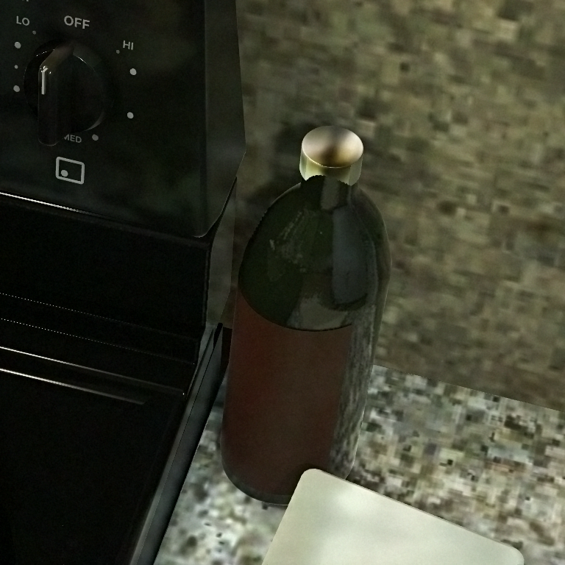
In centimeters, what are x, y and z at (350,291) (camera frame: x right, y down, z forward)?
(3.6, 0.5, 100.0)

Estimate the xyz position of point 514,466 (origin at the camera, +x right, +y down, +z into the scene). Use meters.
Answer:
(0.140, 0.111, 1.156)

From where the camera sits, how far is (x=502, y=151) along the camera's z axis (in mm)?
1037

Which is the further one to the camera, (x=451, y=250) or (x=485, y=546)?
(x=451, y=250)

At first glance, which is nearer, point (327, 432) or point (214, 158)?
point (214, 158)

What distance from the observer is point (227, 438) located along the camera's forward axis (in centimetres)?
111.0

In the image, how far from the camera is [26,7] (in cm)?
93.5

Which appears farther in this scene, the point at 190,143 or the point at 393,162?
the point at 393,162

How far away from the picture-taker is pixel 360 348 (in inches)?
40.89

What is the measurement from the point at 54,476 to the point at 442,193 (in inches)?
10.54

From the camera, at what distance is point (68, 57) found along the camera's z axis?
92.9 cm

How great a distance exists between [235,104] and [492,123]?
5.44 inches

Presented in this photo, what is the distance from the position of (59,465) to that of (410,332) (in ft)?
0.770

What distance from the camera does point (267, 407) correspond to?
106.1 centimetres

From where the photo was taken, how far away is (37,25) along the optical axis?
3.082 feet

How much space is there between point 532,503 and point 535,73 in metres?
0.282

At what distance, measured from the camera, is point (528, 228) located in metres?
1.074

